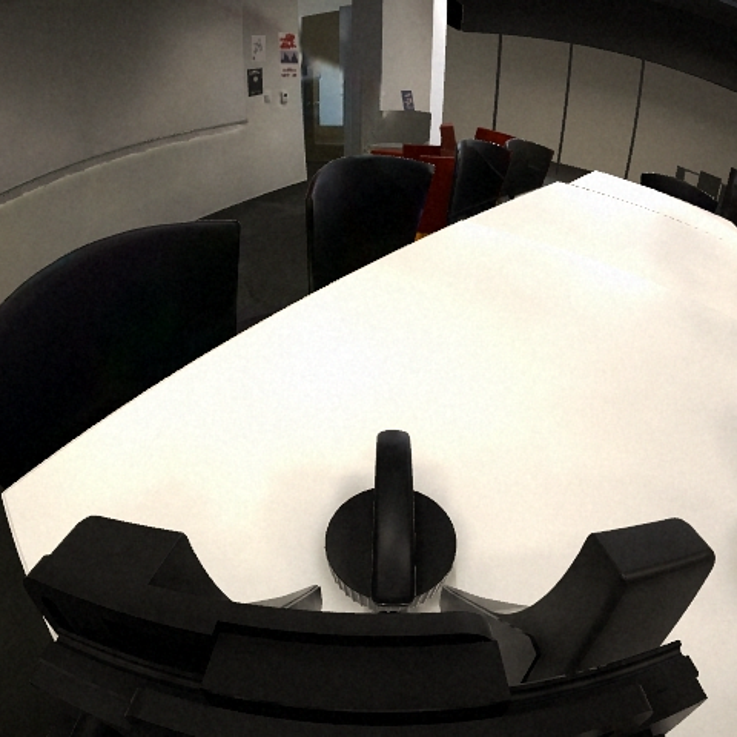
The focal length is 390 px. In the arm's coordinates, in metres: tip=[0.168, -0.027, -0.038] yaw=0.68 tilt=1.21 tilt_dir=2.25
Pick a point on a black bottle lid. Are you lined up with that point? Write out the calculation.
Black bottle lid: pixel (370, 536)
Where the gripper would land, going straight down: (380, 624)
Gap right in the image: about -0.006 m
Gap up in the image: about 0.042 m
Image right, in the arm's axes = (cos(yaw), sin(yaw)) = (cos(0.68), sin(0.68)) = (0.778, 0.629)
Image up, in the arm's axes = (-sin(yaw), cos(yaw)) = (-0.629, 0.778)
Move = gap right * image right + gap up * image up = -0.006 * (0.778, 0.629) + 0.042 * (-0.629, 0.778) = (-0.031, 0.029) m
New position = tip + move = (0.168, -0.027) + (-0.031, 0.029) = (0.137, 0.002) m
Distance to move = sqrt((-0.031)^2 + 0.029^2) = 0.042 m
Lined up (within 0.02 m)? 0.042 >= 0.02, so no
